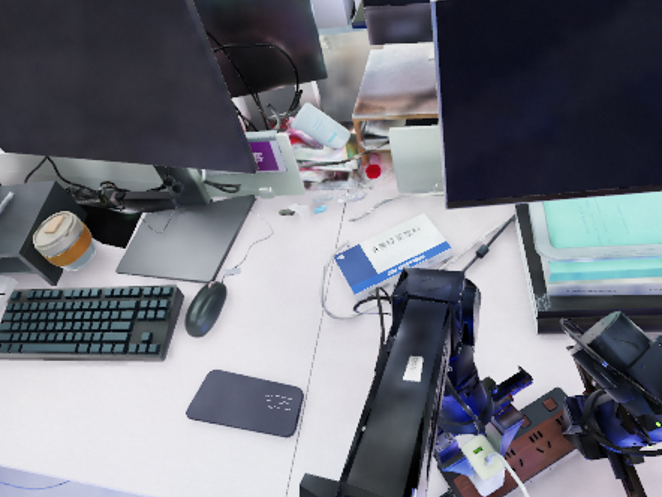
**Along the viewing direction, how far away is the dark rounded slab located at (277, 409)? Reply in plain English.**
The camera depth at the dark rounded slab located at (277, 409) is 771mm.

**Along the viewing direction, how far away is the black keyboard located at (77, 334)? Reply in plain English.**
The camera depth at the black keyboard located at (77, 334) is 926mm.

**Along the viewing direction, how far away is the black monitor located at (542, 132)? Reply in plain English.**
The camera depth at the black monitor located at (542, 132) is 613mm.

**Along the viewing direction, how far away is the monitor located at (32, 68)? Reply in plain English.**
The camera depth at the monitor located at (32, 68) is 757mm.

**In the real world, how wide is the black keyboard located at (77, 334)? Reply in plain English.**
The width across the black keyboard located at (77, 334) works out to 136mm.

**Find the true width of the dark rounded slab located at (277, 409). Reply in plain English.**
The dark rounded slab located at (277, 409) is roughly 79mm across.

